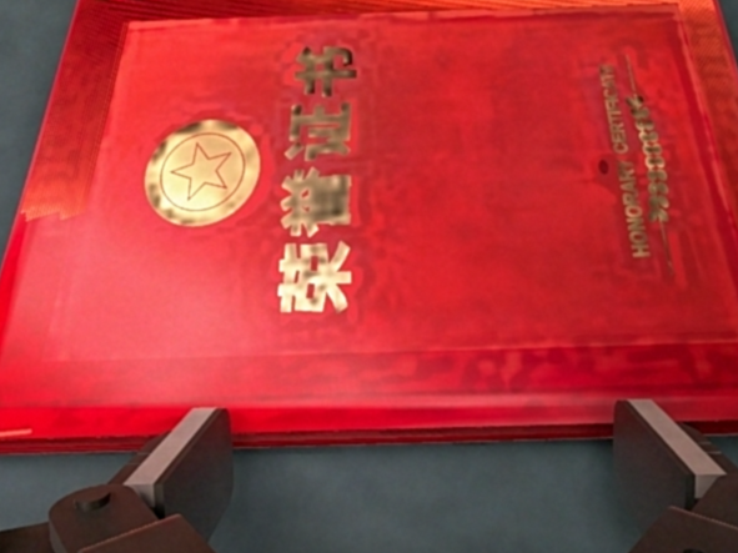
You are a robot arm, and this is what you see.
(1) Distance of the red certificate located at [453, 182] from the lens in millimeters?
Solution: 181 mm.
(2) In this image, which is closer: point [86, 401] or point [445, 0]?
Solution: Point [86, 401].
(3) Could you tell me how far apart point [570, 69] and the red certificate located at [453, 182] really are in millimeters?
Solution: 55 mm.
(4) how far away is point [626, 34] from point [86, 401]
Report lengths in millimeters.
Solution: 191 mm.
